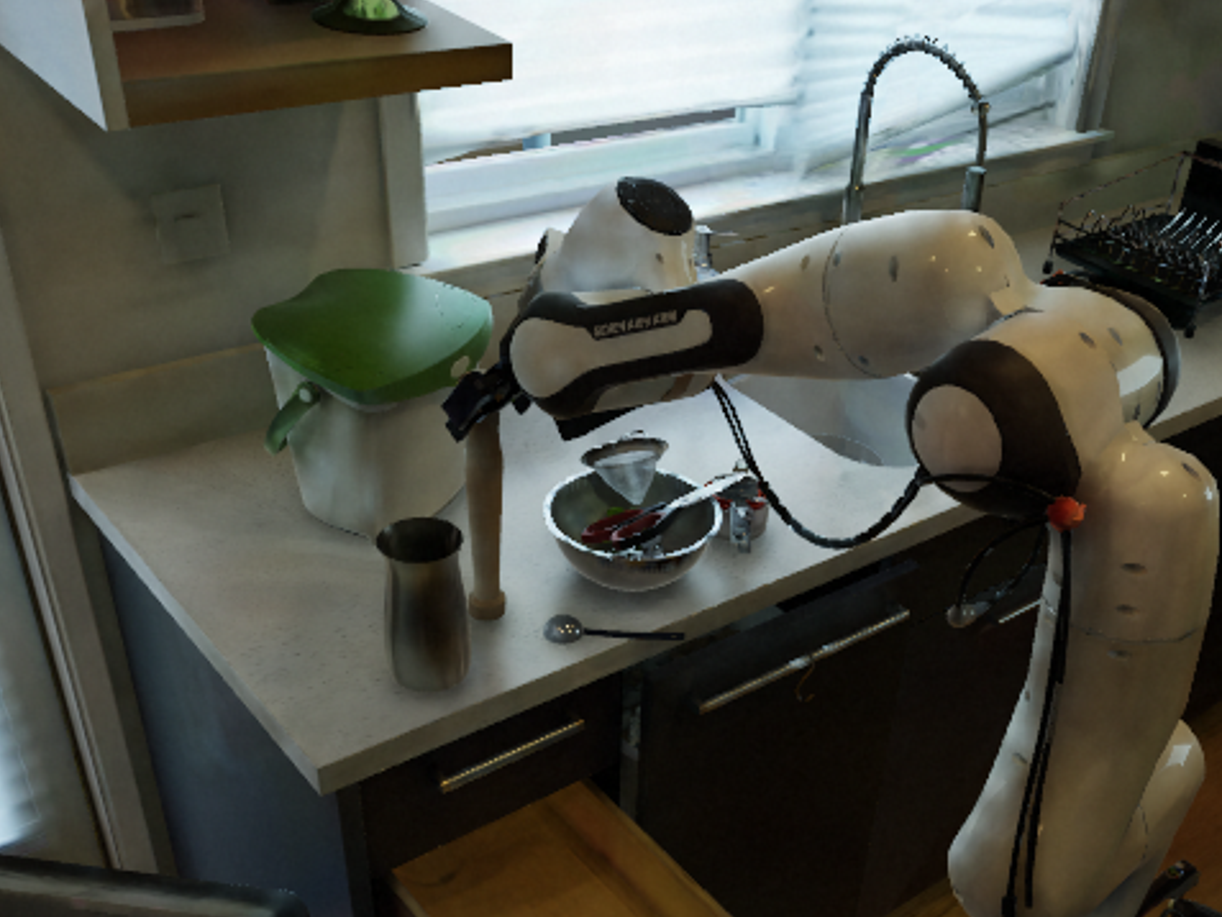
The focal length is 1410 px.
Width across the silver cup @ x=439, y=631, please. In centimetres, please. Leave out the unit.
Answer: 8
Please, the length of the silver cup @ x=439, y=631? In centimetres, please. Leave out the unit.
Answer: 17
